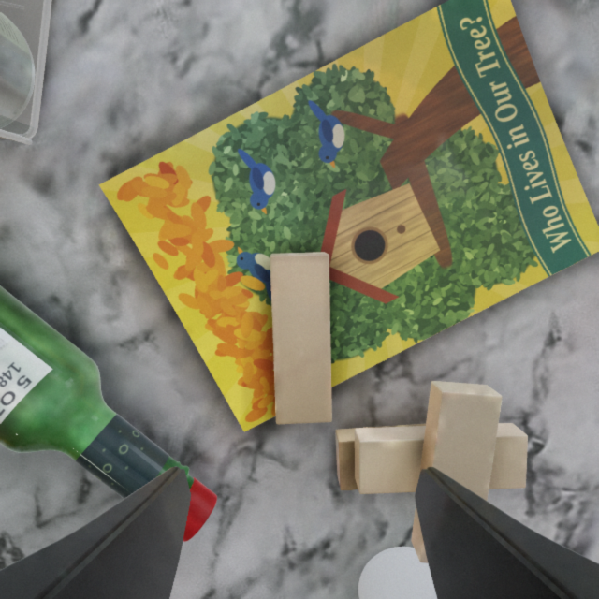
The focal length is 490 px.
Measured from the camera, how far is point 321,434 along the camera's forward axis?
0.798 ft

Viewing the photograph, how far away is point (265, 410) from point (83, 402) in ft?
0.261

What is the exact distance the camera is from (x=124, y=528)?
71 mm

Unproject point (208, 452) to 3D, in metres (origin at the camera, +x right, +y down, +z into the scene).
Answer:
(-0.045, 0.076, 0.242)

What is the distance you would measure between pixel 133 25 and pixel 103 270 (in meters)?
0.110

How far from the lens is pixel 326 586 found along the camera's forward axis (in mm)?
254

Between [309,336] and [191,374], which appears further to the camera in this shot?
[191,374]

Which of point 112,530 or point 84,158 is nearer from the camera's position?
point 112,530

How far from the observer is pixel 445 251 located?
0.225m

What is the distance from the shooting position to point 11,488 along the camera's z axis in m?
0.241

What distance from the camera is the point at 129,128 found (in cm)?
22.1

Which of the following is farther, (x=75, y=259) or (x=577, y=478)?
(x=577, y=478)

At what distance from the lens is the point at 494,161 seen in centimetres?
21.9

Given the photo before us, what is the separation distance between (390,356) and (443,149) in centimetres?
9.7

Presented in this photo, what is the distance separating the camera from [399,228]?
22.2 centimetres

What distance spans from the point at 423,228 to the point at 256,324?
88 millimetres

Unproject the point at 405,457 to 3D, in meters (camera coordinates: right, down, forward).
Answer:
(0.047, 0.069, 0.214)
